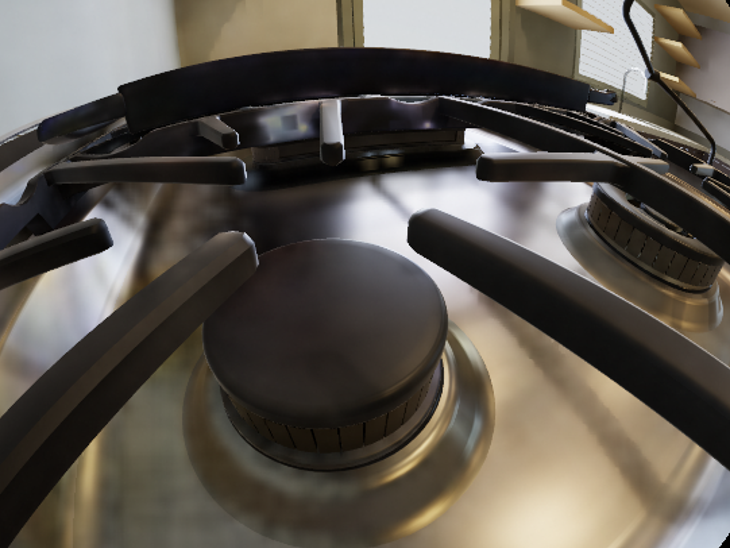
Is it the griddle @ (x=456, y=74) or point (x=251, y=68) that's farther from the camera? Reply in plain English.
It's the griddle @ (x=456, y=74).
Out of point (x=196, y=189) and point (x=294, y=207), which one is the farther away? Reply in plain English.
That's point (x=196, y=189).
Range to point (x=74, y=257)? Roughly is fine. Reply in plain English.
Looks like 4 centimetres.
